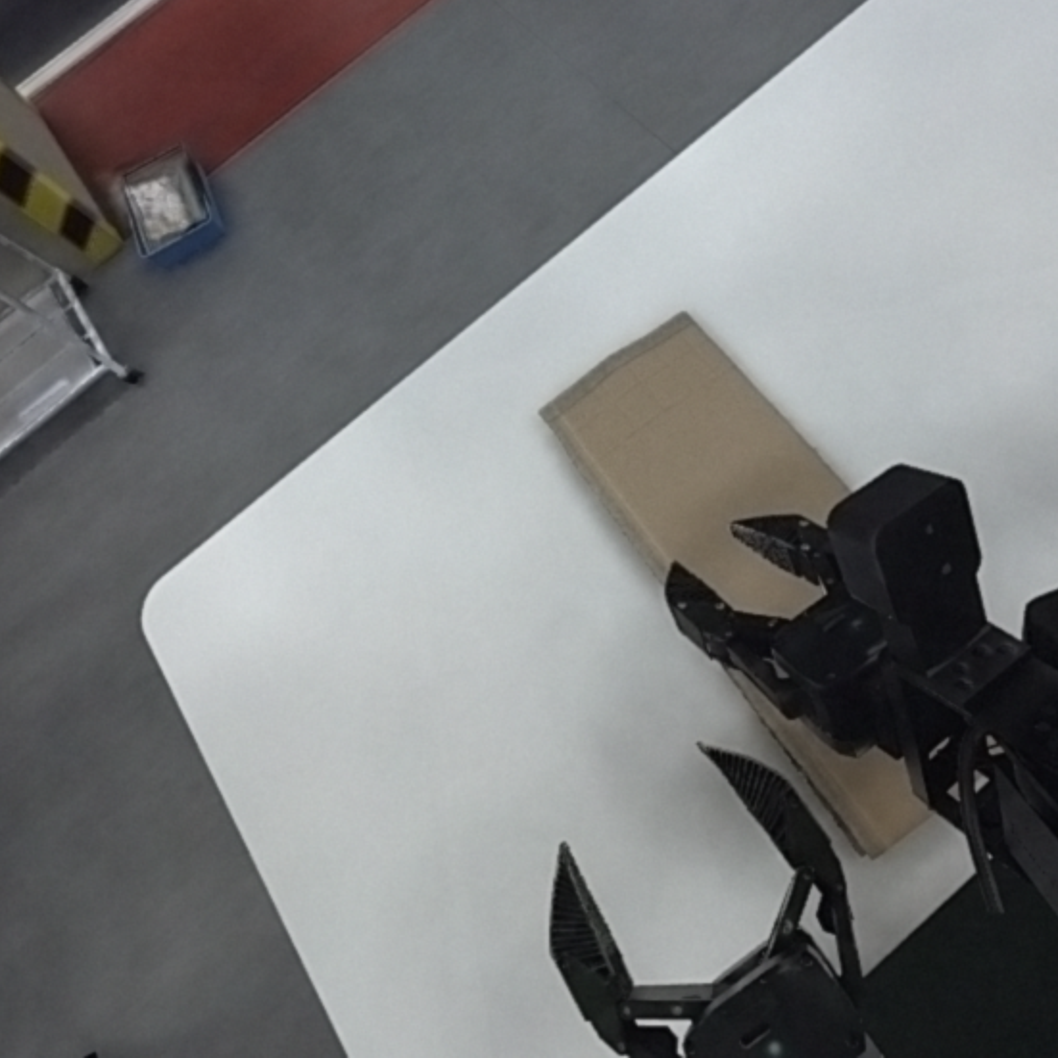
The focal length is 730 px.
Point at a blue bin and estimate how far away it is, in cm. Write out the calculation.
Position in the image: (177, 208)
Opposite edges: (130, 226), (209, 187)
Span in pixels = √((209 - 130)² + (226 - 187)²) = 88 px
Actual span ≈ 22.8 cm
Distance = focal length · actual span / span in pixels = 730 · 22.8 / 88 = 189.1 cm
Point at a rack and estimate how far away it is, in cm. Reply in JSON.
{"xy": [0, 409], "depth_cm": 180.3}
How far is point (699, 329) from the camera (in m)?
0.66
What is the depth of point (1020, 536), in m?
0.55
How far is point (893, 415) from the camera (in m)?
0.60
